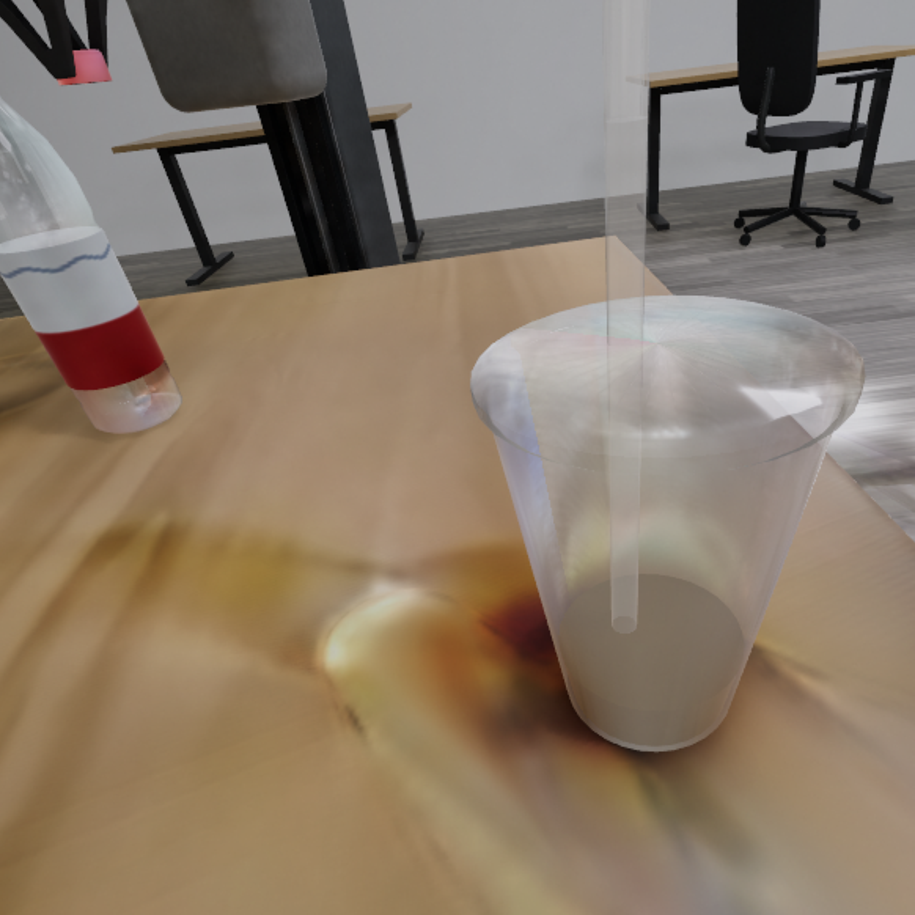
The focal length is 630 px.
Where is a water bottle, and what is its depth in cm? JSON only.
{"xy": [128, 387], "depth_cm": 41.5}
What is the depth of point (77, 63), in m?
0.41
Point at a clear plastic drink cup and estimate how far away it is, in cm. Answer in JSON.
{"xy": [640, 447], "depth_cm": 12.1}
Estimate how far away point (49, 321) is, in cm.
38.1
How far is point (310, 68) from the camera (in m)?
0.66
